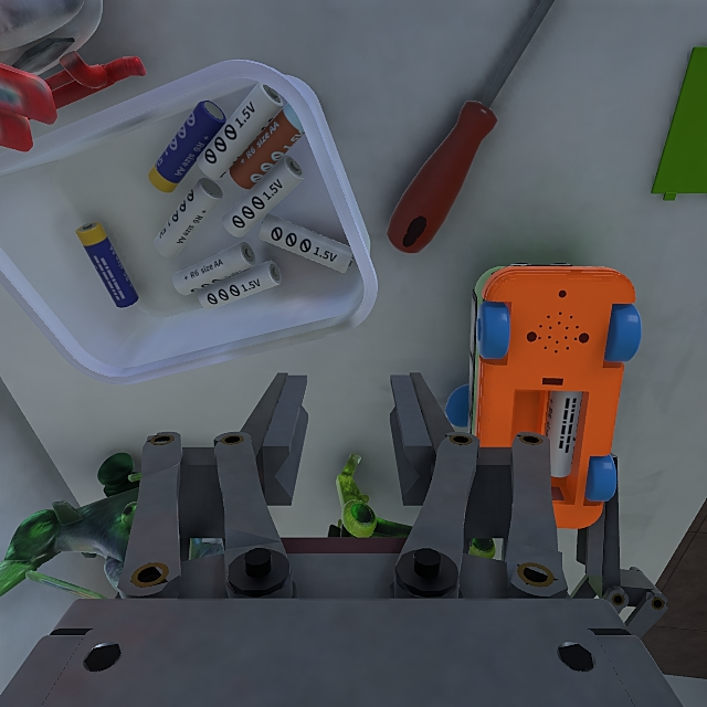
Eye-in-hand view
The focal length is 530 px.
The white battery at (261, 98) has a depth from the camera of 23 cm.
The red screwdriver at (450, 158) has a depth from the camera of 23 cm.
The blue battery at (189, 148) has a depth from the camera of 25 cm.
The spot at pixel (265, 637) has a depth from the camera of 7 cm.
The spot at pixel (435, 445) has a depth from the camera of 15 cm.
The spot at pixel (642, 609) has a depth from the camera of 26 cm.
